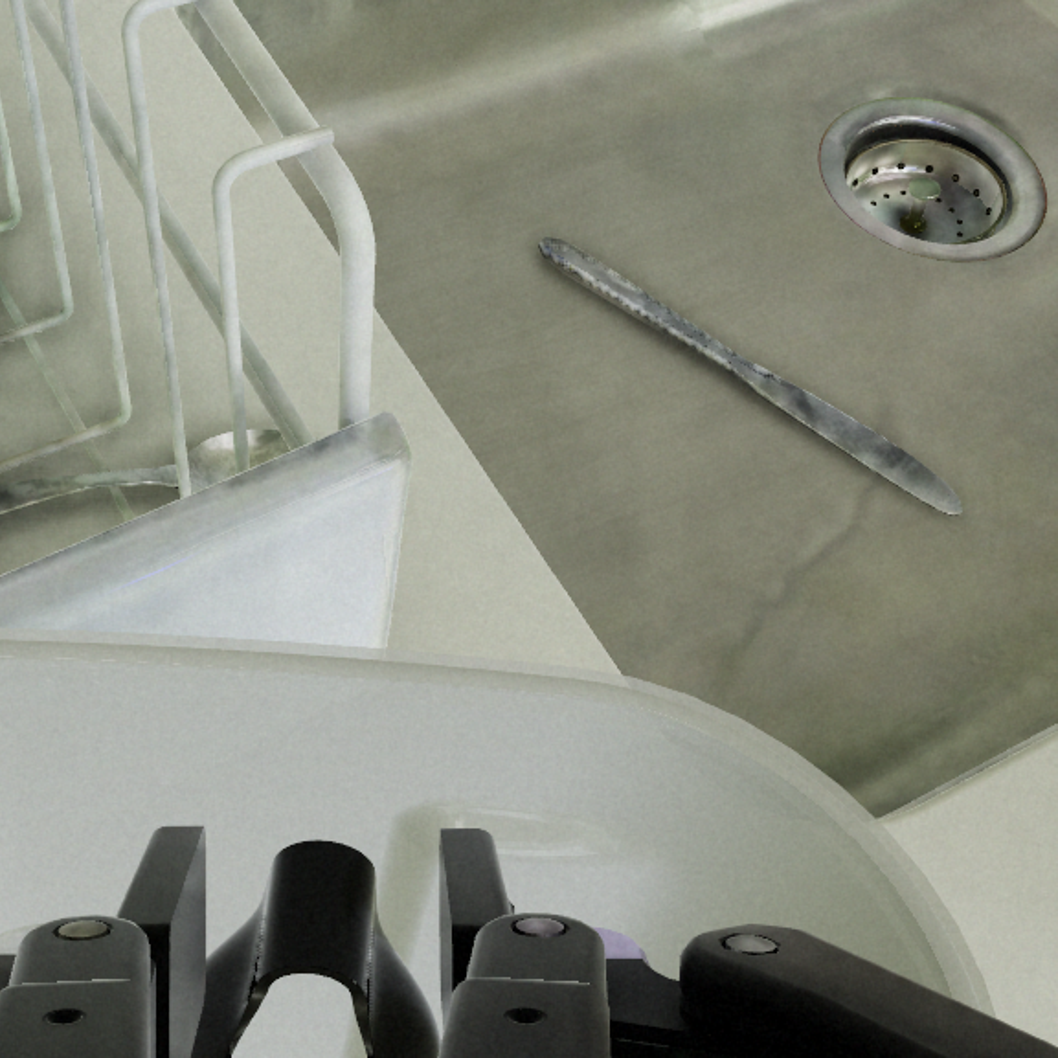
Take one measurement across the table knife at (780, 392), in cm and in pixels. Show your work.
Real size ≈ 21.8 cm
Endpoints: (541, 239), (962, 508)
Size in pixels = √((962 - 541)² + (508 - 239)²) = 500 px
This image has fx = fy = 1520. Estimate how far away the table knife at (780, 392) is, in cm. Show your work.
Depth = focal length · real size / size in pixels = 1520 · 21.8 / 500 = 66.3 cm
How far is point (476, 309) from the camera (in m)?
0.676
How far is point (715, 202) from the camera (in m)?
0.728
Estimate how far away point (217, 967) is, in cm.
23.8
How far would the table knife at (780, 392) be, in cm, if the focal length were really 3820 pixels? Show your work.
Depth = focal length · real size / size in pixels = 3820 · 21.8 / 500 = 166.6 cm
